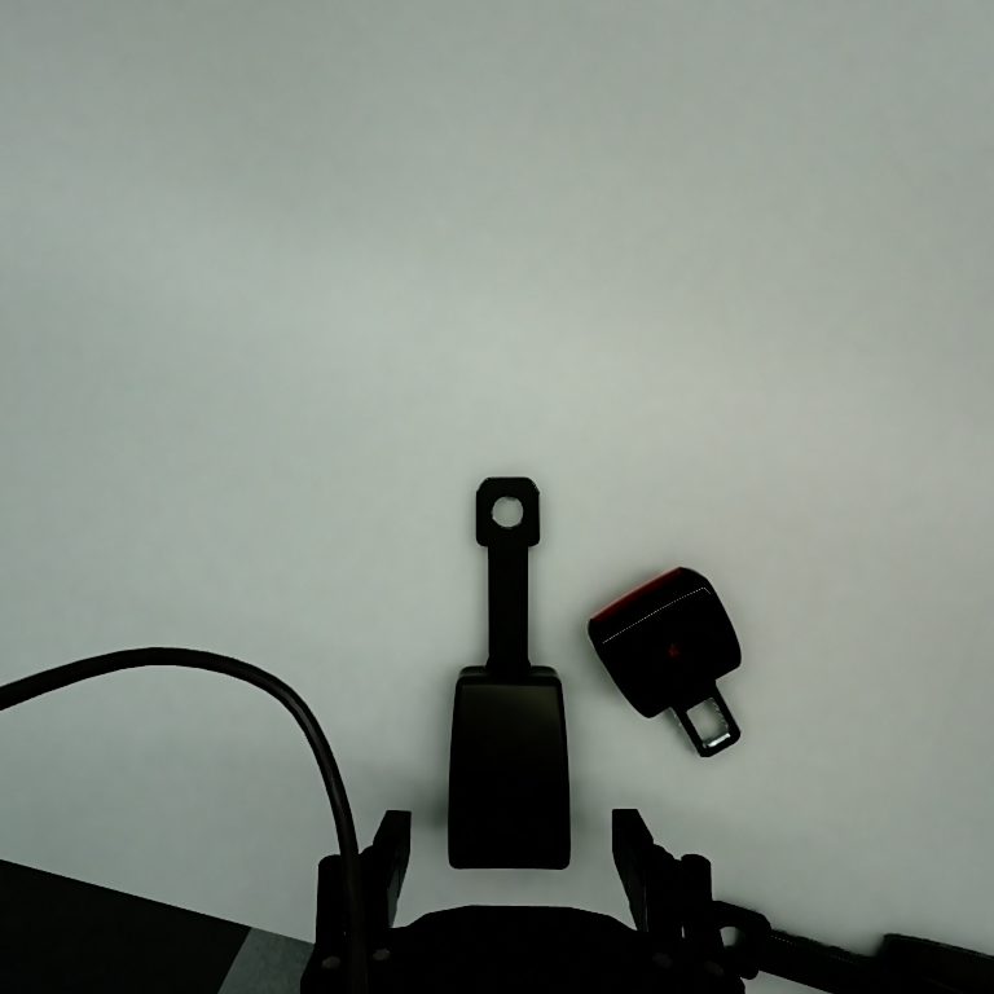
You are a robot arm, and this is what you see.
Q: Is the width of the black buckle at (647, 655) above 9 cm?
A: Nope
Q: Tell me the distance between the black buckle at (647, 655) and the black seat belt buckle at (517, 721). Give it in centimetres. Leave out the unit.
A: 5.8
